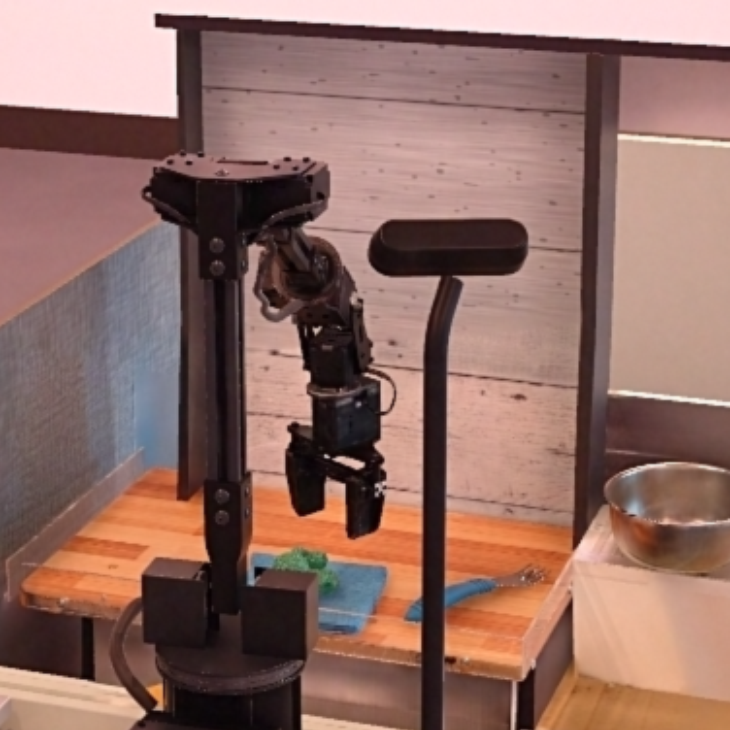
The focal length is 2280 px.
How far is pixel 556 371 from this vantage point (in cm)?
180.3

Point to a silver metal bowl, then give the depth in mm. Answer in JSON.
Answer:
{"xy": [697, 532], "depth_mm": 1680}

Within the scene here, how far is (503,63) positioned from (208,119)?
0.251 meters

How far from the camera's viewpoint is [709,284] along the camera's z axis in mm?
2327

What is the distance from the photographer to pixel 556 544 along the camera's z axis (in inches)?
71.34

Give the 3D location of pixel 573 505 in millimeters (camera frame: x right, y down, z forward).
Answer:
(167, 113, 1835)

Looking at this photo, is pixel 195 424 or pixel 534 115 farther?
pixel 195 424

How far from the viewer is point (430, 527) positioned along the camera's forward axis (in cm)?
133.9

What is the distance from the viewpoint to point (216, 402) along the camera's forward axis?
1.389 meters

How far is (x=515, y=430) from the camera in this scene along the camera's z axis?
1.830 meters

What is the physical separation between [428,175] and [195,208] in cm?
43.4

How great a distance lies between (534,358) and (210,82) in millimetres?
339

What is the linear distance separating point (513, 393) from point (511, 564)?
13.9 centimetres

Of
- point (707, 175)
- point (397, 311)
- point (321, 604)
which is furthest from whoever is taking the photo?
point (707, 175)

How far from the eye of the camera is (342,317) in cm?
161.5

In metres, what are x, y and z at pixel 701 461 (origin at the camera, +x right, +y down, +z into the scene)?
(0.264, 0.075, 1.798)

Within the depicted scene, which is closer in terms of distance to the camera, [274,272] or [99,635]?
[274,272]

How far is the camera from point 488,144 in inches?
69.34
